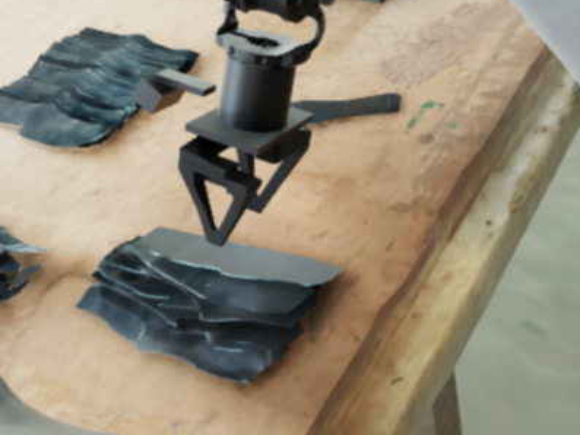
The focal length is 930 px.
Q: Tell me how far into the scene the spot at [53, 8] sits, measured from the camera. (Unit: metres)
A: 1.329
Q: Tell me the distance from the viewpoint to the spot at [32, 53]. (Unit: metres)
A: 1.233
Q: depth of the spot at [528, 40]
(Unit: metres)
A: 1.036
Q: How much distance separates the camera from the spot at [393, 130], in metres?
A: 0.954
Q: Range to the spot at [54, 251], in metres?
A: 0.907
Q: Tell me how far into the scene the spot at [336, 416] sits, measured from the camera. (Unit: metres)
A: 0.718
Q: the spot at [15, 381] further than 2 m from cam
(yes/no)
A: no
